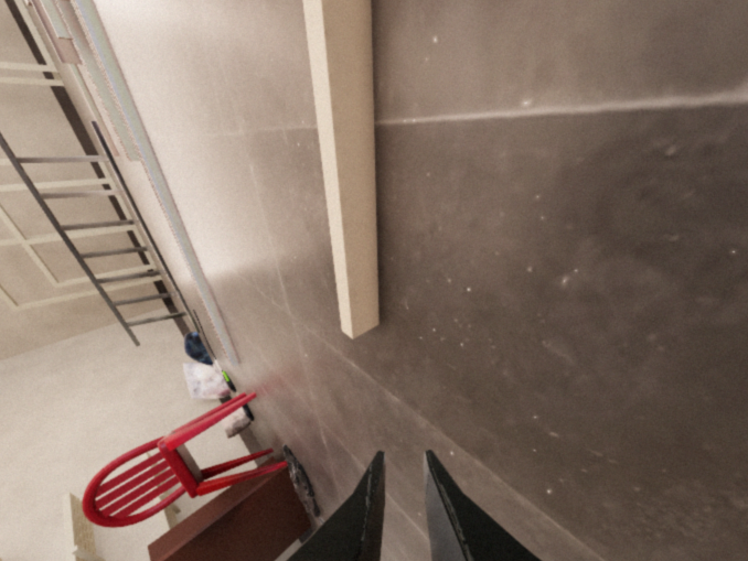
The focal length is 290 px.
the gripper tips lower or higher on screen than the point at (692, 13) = lower
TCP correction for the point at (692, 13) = right: 10 centimeters, then up: 14 centimeters
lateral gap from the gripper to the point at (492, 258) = right: 6 centimeters
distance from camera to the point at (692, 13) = 10 centimeters
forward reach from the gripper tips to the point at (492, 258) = 11 centimeters
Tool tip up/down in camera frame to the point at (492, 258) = up
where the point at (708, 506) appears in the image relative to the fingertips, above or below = below
